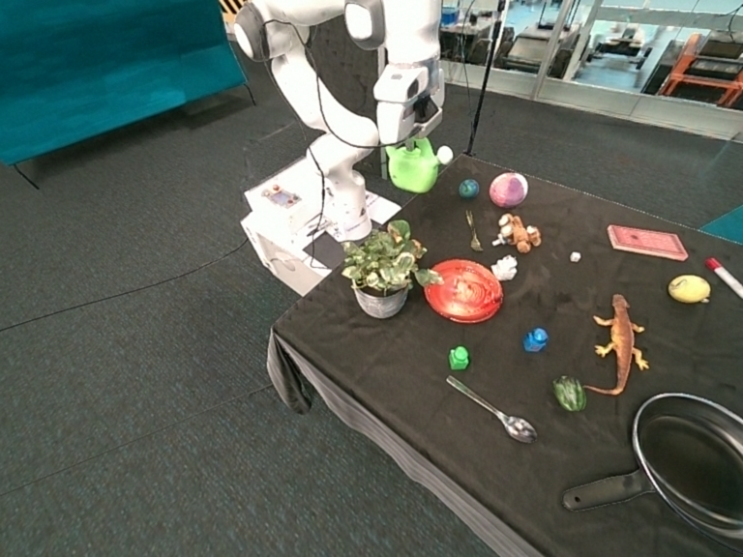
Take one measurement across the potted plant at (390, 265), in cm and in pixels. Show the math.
Real size ~ 18.2 cm
Opposite edges: (352, 288), (423, 246)
Apparent size = sqrt((423 - 352)**2 + (288 - 246)**2) = 82 px
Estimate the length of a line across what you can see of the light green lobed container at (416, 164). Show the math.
Real size ~ 14.9 cm
Opposite edges: (388, 169), (451, 158)
Apparent size = sqrt((451 - 388)**2 + (169 - 158)**2) = 64 px
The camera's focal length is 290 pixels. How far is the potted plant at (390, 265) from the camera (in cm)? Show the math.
Depth = focal length * real size / apparent size = 290 * 18.2 / 82 = 64.4 cm
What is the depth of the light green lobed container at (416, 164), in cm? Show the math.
Depth = focal length * real size / apparent size = 290 * 14.9 / 64 = 67.5 cm
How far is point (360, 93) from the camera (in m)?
1.712
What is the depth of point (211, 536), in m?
0.927
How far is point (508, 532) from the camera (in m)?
0.511
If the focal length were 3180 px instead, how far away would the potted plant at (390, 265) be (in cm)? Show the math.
Depth = focal length * real size / apparent size = 3180 * 18.2 / 82 = 705.8 cm
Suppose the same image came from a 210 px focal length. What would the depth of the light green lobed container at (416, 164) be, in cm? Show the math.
Depth = focal length * real size / apparent size = 210 * 14.9 / 64 = 48.9 cm
